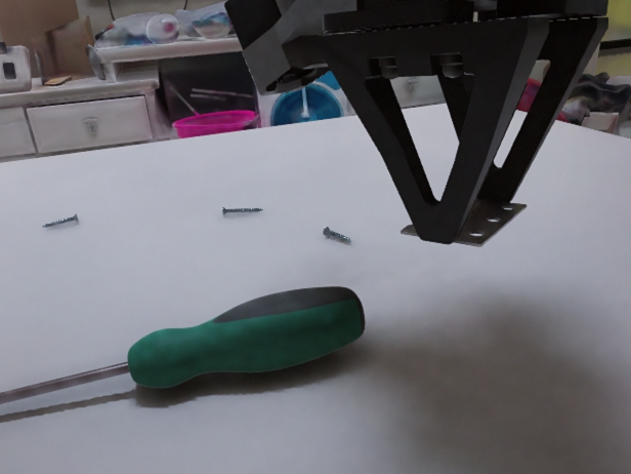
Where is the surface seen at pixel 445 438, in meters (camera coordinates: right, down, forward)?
(0.050, 0.077, 0.208)

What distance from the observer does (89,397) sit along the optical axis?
0.794 ft

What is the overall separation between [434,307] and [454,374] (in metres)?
0.06

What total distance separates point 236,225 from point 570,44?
27.1 cm

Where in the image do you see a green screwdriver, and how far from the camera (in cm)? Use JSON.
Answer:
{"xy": [334, 316], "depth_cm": 24.3}

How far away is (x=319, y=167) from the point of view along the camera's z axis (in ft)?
1.81

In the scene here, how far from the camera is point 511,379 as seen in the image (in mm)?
237

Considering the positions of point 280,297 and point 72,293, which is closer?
point 280,297

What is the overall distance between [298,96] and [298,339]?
1.87m

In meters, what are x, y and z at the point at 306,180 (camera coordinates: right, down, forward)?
(-0.008, -0.053, 0.518)

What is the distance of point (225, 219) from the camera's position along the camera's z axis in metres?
0.44

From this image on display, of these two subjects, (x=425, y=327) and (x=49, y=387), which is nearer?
(x=49, y=387)

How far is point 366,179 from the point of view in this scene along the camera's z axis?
50.9cm

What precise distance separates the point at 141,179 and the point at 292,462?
1.372 ft

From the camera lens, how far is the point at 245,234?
405 mm

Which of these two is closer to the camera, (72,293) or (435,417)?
(435,417)

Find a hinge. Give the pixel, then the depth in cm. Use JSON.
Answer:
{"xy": [481, 214], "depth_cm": 22.7}

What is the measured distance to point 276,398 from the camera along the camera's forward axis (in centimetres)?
23.4

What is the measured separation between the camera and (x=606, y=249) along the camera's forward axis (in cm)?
34.6
